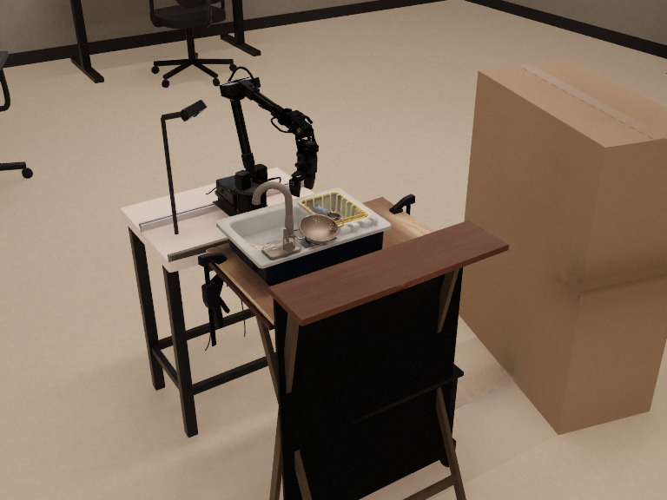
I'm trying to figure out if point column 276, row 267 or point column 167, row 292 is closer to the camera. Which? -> point column 276, row 267
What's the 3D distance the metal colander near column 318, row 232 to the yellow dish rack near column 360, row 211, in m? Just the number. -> 0.17
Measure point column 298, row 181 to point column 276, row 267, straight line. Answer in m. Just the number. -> 0.26
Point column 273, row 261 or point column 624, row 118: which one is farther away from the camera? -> point column 624, row 118
